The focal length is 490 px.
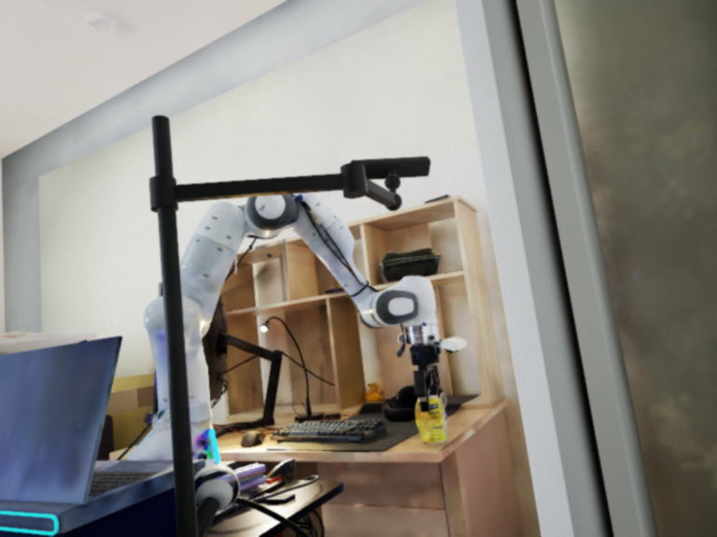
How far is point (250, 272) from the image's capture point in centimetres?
252.2

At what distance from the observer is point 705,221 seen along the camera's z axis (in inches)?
65.16

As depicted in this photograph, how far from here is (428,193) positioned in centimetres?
213.7

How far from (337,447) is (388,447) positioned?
15.2cm

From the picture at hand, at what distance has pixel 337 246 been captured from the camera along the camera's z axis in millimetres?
1172

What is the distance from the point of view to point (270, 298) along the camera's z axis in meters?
2.50

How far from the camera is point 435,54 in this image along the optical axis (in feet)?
7.13

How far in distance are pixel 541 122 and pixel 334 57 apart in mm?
1907

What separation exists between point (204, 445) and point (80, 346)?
1.188ft

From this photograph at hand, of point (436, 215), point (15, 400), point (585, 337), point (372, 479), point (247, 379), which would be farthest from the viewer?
point (247, 379)

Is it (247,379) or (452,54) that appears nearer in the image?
(452,54)

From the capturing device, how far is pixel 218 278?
1.13 m

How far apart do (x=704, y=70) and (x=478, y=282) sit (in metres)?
1.07

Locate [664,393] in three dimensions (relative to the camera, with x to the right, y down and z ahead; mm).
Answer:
(1053, 433, 1671)

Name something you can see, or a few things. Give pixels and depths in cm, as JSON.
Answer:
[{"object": "black gooseneck lamp", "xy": [264, 326], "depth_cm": 171.7}]

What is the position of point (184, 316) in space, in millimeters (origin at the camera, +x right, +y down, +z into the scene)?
(-366, 101, 1020)

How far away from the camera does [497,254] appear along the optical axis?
0.56 metres
